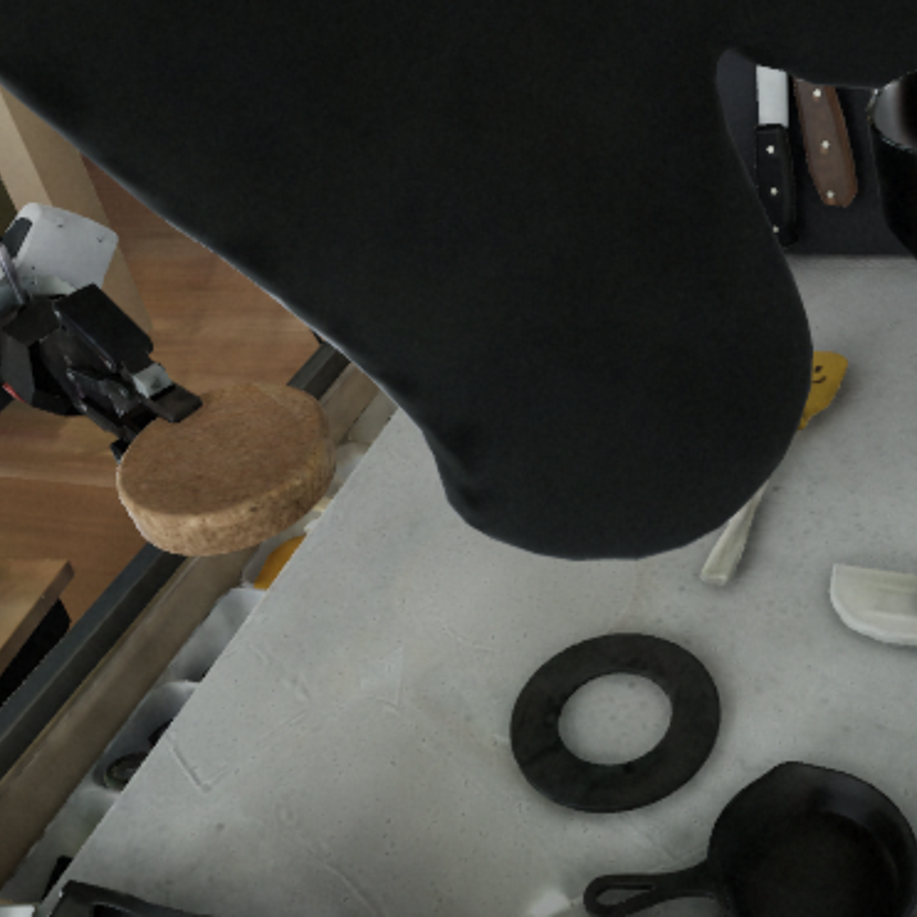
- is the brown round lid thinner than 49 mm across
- No.
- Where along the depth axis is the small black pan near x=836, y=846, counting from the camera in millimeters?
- 537 mm.
